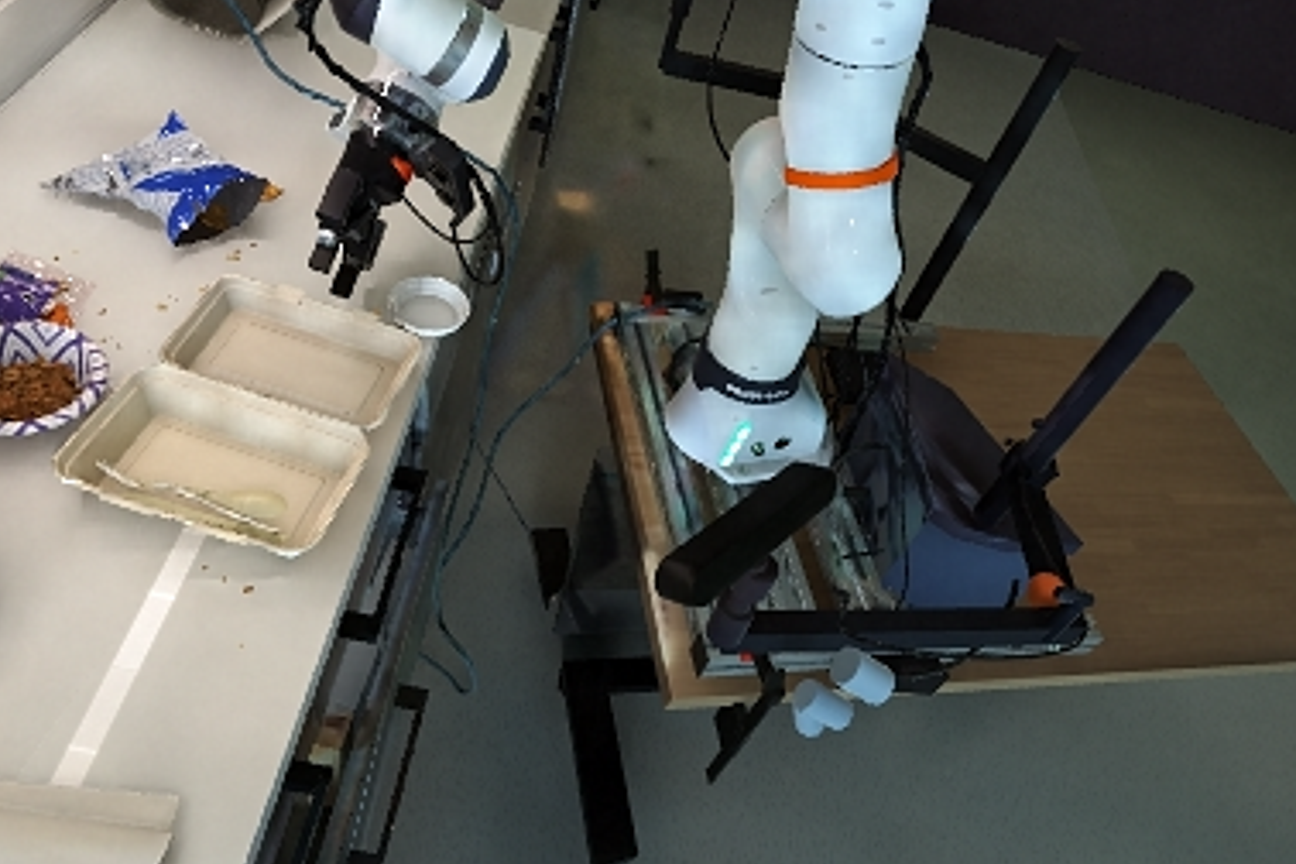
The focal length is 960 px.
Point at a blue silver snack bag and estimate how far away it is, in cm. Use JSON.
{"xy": [180, 183], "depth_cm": 109.3}
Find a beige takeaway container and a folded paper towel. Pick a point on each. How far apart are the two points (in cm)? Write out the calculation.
Beige takeaway container: pixel (241, 420), depth ≈ 93.9 cm
Folded paper towel: pixel (22, 838), depth ≈ 67.2 cm
Gap in the image plane ≈ 30.5 cm
Depth gap = 93.9 - 67.2 = 26.7 cm
Distance = √(gap in the image plane² + depth gap²) = √(30.5² + 26.7²) = 40.5 cm
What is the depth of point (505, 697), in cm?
176.9
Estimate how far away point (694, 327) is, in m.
1.382
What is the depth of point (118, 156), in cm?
112.9
